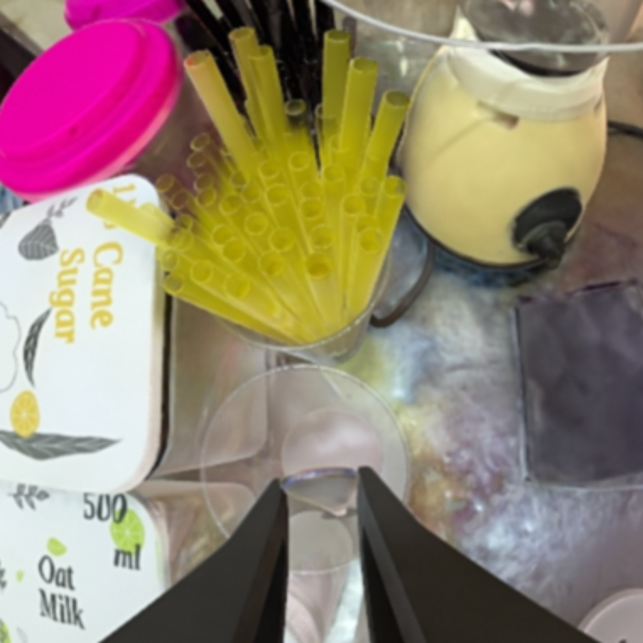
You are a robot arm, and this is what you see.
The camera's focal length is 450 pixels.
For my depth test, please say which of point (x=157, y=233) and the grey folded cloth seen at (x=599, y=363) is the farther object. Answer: The grey folded cloth seen at (x=599, y=363), I'd say.
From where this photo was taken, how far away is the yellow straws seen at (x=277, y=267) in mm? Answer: Close to 150 millimetres.
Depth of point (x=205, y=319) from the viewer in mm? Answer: Approximately 225 millimetres.
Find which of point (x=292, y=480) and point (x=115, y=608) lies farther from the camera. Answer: Point (x=115, y=608), by depth.
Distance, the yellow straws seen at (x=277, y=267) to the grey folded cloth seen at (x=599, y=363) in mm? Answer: roughly 289 millimetres
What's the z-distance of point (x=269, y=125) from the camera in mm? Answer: It's roughly 159 millimetres from the lens.
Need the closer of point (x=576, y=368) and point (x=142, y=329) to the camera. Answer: Point (x=142, y=329), I think.
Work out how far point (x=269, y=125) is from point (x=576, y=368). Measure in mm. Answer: Roughly 289 millimetres in a straight line.
